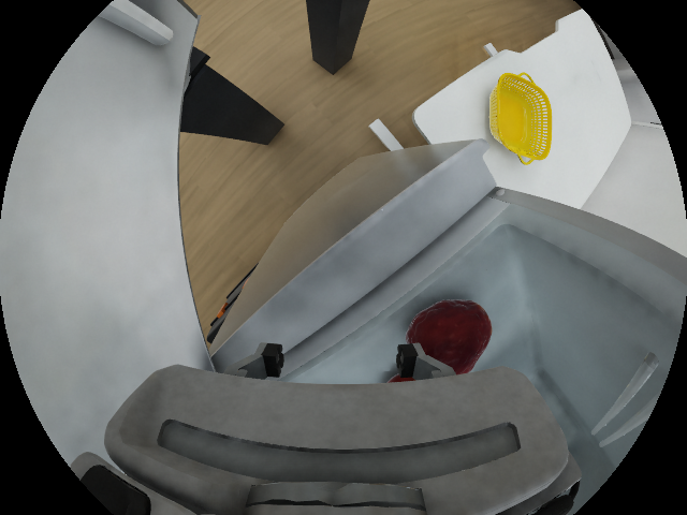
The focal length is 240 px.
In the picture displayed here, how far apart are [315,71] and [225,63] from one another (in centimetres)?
50.1

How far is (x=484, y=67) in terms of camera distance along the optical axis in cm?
37.7

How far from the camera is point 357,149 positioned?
1134mm

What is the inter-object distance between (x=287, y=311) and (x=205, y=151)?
4.028 feet

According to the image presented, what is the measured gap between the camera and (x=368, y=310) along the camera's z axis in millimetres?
239

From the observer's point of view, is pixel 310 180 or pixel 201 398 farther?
pixel 310 180

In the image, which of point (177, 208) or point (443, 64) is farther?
point (443, 64)

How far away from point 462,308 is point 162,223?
0.868 ft

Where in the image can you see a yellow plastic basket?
[510,111]

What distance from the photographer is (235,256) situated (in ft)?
4.325

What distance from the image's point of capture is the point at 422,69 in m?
0.957

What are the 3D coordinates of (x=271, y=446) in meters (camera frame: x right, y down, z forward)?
(-0.026, 0.069, 0.065)

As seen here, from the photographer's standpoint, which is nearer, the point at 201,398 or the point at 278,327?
the point at 201,398

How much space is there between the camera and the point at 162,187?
15.5 cm

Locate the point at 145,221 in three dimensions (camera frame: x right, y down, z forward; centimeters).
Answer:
(-15.4, -2.8, 13.8)

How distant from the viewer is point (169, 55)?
0.105 meters

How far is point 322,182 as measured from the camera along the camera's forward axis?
119.2cm

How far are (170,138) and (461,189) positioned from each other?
286 millimetres
